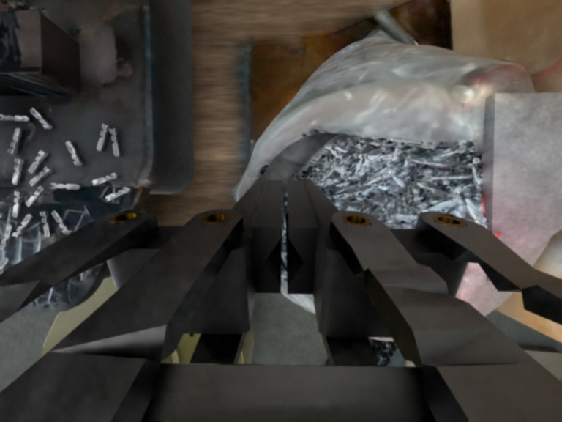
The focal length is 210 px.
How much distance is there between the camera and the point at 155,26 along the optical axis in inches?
5.37

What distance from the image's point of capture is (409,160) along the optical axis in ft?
0.437

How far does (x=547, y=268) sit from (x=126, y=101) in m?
0.296

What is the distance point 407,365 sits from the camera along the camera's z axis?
863mm

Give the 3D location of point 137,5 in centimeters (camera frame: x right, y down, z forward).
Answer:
(-8.8, -12.7, 13.1)

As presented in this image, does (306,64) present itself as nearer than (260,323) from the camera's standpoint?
Yes

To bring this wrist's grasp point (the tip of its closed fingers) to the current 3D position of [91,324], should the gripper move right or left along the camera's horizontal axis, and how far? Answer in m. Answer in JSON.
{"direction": "left", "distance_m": 0.020}

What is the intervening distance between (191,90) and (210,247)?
0.202 meters

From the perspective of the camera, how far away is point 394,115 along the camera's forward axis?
122mm

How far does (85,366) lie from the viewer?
0.017 metres

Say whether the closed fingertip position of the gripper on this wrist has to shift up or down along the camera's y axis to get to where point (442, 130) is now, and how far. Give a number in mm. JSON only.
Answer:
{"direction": "up", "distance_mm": 41}

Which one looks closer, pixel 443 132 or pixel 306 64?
pixel 443 132

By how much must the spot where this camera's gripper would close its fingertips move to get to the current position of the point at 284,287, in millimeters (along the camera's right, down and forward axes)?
(1, 52, 26)

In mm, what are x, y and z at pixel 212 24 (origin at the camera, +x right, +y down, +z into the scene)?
(-62, -169, 193)

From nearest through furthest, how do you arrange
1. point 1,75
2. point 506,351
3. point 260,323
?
point 506,351, point 1,75, point 260,323

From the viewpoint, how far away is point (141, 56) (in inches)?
5.20

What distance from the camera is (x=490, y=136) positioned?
114 mm

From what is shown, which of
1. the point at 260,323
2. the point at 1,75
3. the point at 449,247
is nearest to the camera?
the point at 449,247

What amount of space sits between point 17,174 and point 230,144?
140 millimetres

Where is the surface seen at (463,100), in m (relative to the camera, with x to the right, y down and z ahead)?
(0.099, -0.060, 0.116)

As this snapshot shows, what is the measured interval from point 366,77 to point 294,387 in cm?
14.6

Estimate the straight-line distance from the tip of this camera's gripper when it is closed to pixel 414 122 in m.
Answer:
0.088

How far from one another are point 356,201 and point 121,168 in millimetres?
151

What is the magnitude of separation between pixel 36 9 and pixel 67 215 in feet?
0.426

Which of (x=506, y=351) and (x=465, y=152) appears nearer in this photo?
(x=506, y=351)

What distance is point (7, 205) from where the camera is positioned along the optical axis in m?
0.135

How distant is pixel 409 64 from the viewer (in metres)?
0.121
